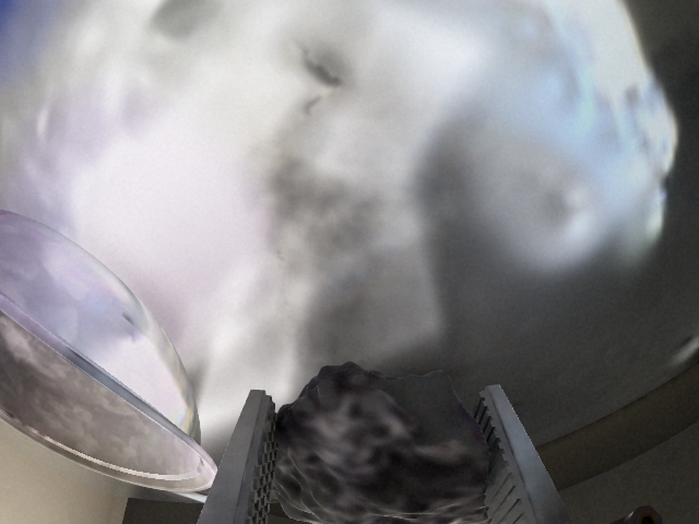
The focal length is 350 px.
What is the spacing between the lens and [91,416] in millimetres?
150

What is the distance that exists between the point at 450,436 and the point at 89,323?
0.096 metres

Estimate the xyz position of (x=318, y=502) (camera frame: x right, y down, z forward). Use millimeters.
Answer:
(-10, 80, 96)

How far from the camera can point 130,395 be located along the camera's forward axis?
0.063m

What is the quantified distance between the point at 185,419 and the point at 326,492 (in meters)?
0.050

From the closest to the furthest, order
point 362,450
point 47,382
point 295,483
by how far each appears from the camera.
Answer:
point 362,450
point 295,483
point 47,382

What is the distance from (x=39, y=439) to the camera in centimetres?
12.9

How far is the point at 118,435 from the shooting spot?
14.9 cm

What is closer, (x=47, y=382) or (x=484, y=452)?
(x=484, y=452)

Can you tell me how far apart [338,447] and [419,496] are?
1.11 inches

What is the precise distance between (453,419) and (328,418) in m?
0.033

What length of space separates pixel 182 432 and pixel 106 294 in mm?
44

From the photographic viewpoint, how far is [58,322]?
60 mm

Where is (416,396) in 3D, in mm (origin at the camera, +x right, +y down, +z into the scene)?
(17, 34, 82)

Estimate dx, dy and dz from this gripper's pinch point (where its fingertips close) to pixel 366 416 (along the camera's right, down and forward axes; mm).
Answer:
(-5, -9, -26)

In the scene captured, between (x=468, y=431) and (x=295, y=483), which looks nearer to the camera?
(x=468, y=431)

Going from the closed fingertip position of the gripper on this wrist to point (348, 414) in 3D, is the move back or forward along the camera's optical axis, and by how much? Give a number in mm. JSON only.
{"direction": "back", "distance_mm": 28}

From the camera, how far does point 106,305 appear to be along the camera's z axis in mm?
78

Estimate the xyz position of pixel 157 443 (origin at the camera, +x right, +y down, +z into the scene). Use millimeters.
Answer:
(-99, 94, 142)

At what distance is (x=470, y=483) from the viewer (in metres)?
0.077

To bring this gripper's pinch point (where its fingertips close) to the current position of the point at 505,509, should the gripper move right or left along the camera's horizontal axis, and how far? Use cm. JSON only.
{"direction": "right", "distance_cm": 3.2}

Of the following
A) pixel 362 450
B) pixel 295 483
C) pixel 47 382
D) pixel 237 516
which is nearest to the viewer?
pixel 237 516

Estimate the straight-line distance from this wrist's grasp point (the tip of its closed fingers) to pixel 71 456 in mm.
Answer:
189

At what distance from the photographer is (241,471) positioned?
73mm

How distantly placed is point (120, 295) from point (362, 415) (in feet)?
0.256

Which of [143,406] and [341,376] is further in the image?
[341,376]

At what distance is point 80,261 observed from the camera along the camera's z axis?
3.13 inches
